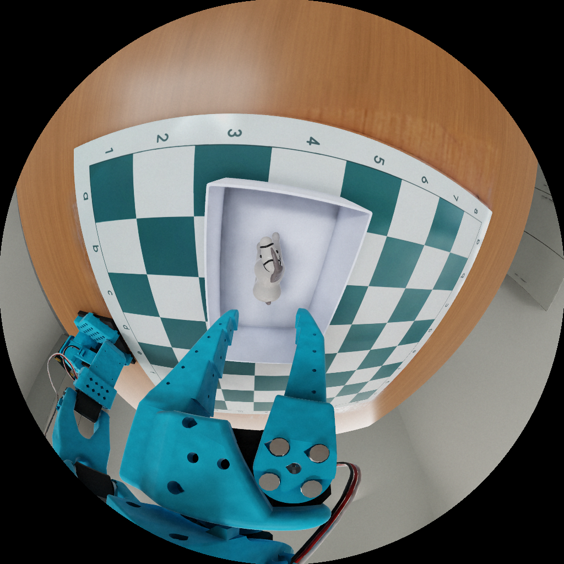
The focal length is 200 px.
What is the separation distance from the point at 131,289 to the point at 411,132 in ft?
1.039

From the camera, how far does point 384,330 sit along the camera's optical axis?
24.3 centimetres

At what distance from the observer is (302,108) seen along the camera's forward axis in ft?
0.334

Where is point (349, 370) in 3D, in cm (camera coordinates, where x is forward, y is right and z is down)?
(29.2, 11.4, 14.9)

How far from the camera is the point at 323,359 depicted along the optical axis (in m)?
0.076

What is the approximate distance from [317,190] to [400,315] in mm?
201

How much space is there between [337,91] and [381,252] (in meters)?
0.151

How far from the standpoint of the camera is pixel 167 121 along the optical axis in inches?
3.62

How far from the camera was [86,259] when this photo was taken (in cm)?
14.2

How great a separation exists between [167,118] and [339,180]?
0.145 meters

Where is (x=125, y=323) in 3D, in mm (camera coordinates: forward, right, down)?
(194, -204, 54)

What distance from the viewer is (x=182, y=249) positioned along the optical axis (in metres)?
0.153

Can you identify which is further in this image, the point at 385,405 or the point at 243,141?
the point at 385,405

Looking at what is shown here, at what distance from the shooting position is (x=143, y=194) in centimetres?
12.0

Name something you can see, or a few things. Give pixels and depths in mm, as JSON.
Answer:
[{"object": "grey toy horse", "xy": [269, 291], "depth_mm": 133}]

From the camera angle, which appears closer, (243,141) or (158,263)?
(243,141)

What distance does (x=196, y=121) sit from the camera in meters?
0.097

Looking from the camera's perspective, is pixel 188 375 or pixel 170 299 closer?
pixel 188 375
